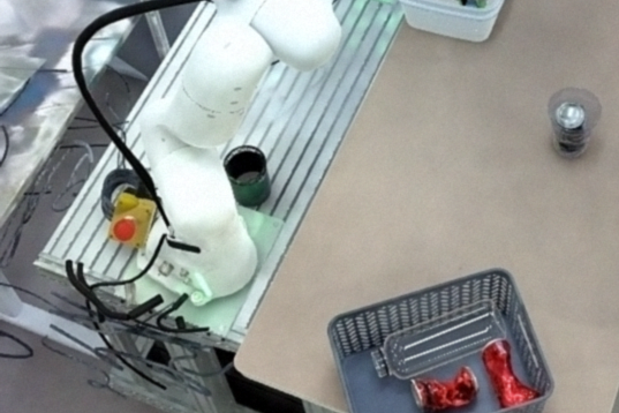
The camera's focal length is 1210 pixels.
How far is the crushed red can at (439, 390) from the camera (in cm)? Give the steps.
Real span ≈ 10.9 cm
Endpoints: (414, 397), (477, 381)
Span in pixels = √((477 − 414)² + (397 − 381)²) = 65 px
Depth = focal length × real span ÷ span in pixels = 1210 × 10.9 ÷ 65 = 202.9 cm
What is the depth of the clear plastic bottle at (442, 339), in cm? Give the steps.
Real span ≈ 21.6 cm
Endpoints: (375, 365), (501, 317)
Span in pixels = √((501 − 375)² + (365 − 317)²) = 135 px
Depth = focal length × real span ÷ span in pixels = 1210 × 21.6 ÷ 135 = 193.6 cm
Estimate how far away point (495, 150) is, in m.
2.208
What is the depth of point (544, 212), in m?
2.125
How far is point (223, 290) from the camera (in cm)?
218.0
